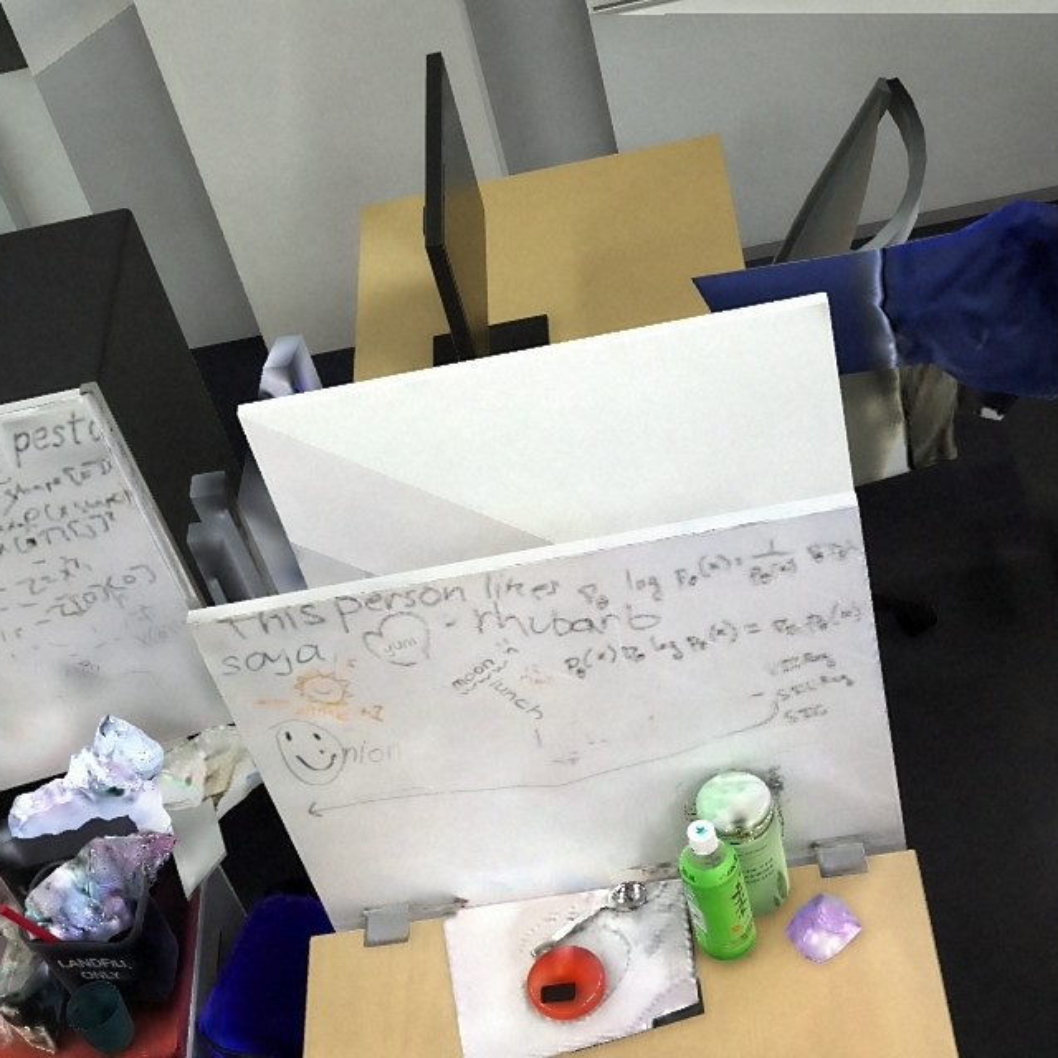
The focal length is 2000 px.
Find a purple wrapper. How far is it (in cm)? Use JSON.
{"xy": [814, 934], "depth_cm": 227.6}
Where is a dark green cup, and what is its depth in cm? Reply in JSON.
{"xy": [108, 1024], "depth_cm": 256.4}
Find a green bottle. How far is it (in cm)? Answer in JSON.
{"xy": [729, 903], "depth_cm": 220.8}
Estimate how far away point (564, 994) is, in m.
2.278
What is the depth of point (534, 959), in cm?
234.6
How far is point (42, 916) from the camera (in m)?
2.589
